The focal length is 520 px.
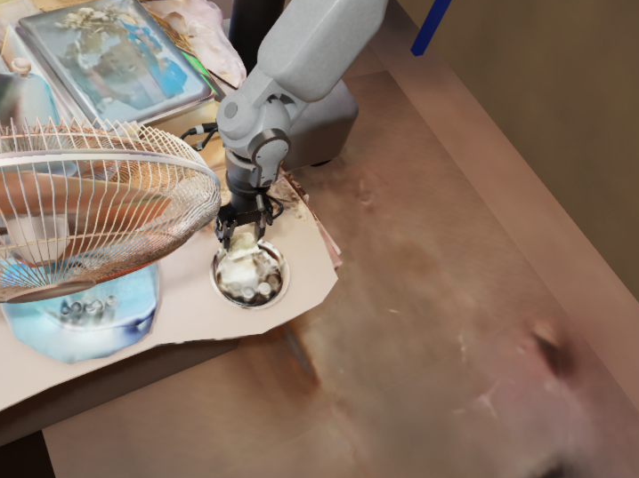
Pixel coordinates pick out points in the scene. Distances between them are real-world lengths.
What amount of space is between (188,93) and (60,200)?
526 millimetres

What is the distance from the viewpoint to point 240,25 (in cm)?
133.6

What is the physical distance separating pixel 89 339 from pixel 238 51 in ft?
2.900

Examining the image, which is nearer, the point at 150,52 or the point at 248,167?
the point at 248,167

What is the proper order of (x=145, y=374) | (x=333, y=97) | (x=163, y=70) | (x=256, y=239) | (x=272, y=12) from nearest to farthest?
1. (x=256, y=239)
2. (x=163, y=70)
3. (x=145, y=374)
4. (x=272, y=12)
5. (x=333, y=97)

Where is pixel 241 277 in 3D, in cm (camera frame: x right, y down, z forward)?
(-14.7, 7.3, 98.3)

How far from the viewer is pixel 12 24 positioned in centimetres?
100.5

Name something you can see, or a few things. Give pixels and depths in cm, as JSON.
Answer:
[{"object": "scale tray", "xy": [121, 59], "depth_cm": 101.6}, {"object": "table fan", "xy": [63, 306], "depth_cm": 83.4}, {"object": "round metal dish", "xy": [217, 256], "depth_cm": 98.0}]

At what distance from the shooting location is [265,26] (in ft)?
4.366

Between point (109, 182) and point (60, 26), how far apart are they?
699 mm

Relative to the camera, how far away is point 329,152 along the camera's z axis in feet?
5.472

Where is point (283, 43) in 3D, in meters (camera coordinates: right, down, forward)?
(-0.044, -0.239, 0.642)

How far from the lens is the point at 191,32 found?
1.228 metres

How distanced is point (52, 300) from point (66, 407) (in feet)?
1.372

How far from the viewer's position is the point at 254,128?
67.4cm

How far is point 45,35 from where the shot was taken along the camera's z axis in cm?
101.0

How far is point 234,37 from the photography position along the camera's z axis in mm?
1381

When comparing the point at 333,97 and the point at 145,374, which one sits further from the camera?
the point at 333,97
